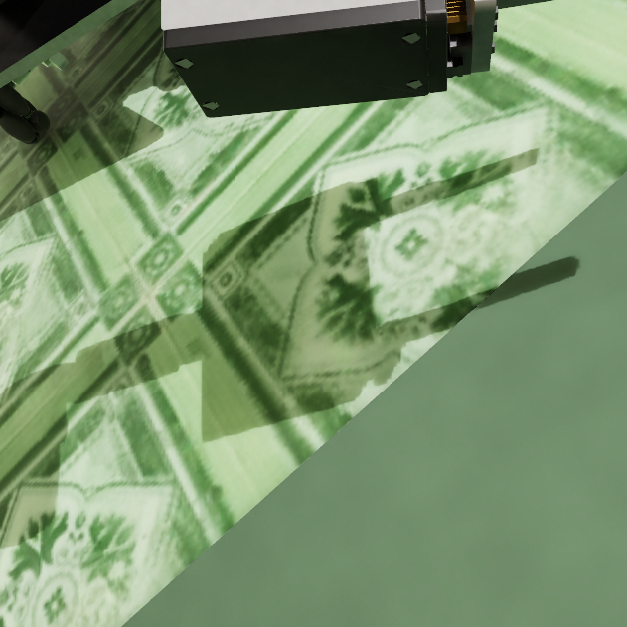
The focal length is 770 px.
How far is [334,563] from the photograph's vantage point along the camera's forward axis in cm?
37.5

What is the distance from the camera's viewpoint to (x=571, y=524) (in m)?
0.317

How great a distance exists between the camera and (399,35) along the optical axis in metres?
0.225

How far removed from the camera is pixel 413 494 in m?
0.367

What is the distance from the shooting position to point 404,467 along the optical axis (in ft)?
1.238

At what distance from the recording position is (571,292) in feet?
1.210

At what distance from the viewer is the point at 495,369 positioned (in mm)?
374

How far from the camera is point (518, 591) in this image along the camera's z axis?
31.7 cm

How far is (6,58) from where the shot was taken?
61.3 centimetres

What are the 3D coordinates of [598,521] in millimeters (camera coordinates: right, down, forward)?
(119, 87, 311)
